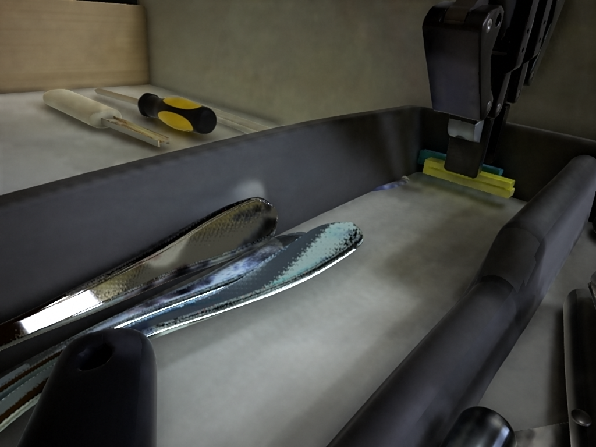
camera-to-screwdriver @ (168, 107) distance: 38 centimetres
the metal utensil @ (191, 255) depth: 16 centimetres
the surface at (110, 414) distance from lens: 8 centimetres
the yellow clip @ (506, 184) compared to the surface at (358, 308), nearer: the surface at (358, 308)
